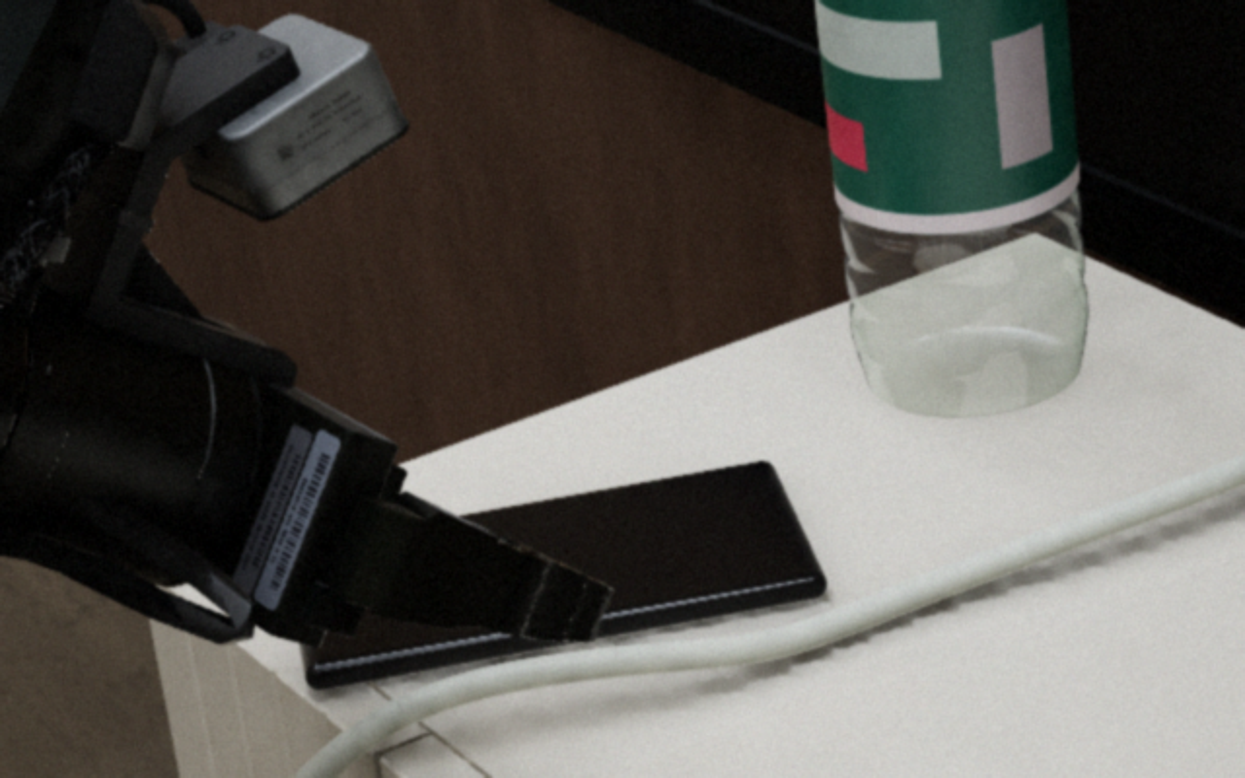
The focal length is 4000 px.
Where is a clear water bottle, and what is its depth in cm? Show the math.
Position in the image: (924, 197)
Endpoints: (840, 213), (1079, 194)
Apparent size = √((1079 − 840)² + (213 − 194)²) = 240 px
True size ≈ 6.7 cm
Depth = focal length × true size / apparent size = 4000 × 6.7 / 240 = 111.7 cm
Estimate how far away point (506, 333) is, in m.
1.79
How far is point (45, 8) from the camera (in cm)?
7.9
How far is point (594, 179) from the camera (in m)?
1.67
